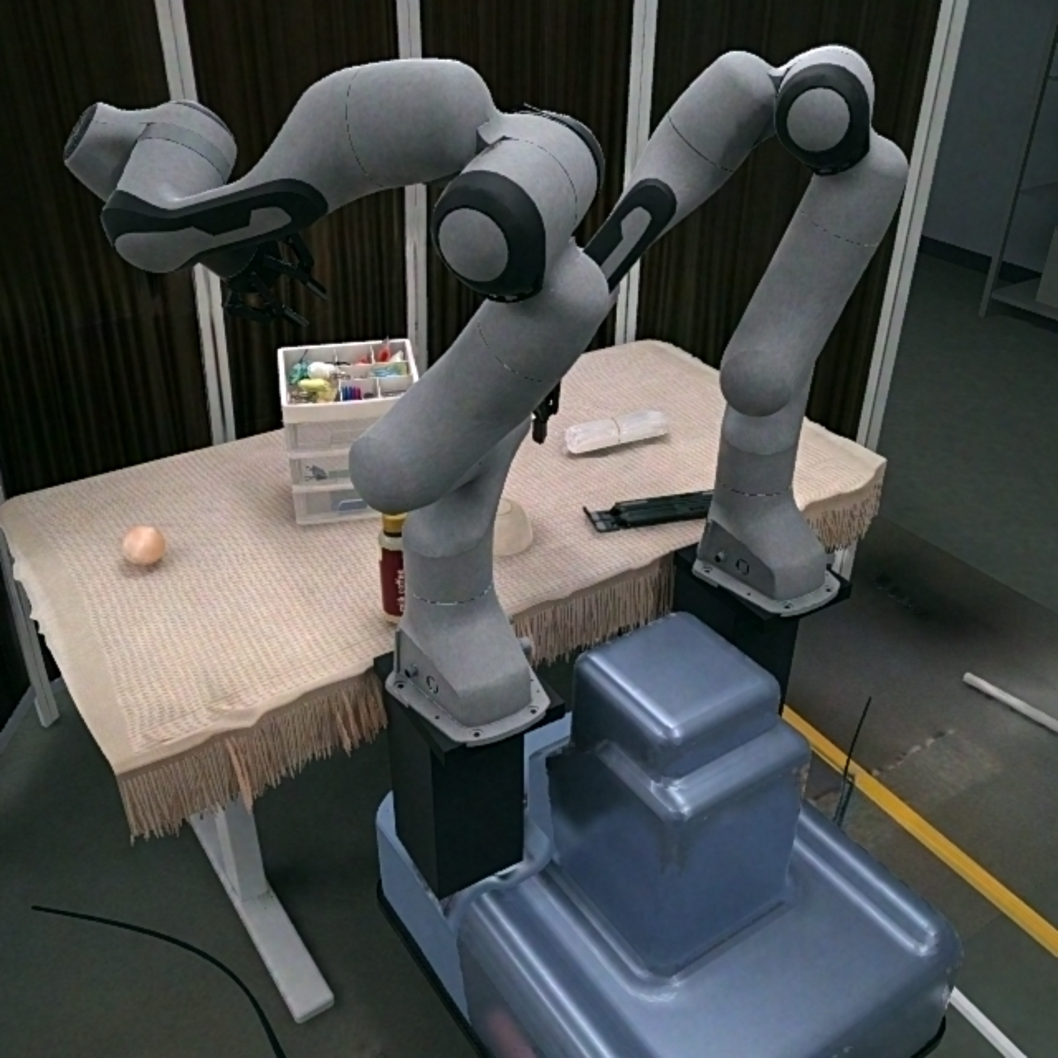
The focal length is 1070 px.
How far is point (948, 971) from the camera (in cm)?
148.2
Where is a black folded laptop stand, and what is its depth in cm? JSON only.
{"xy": [638, 518], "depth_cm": 171.7}
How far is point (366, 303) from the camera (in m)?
2.486
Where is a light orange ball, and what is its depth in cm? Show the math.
Pixel: (136, 548)
Edges: (122, 545), (164, 545)
Span in the image = 164 − 122 = 42 px
True span ≈ 6.0 cm
Distance = focal length × true span ÷ span in the image = 1070 × 6.0 ÷ 42 = 152.9 cm
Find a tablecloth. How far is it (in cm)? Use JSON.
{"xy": [240, 546], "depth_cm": 167.3}
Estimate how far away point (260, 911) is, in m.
1.932
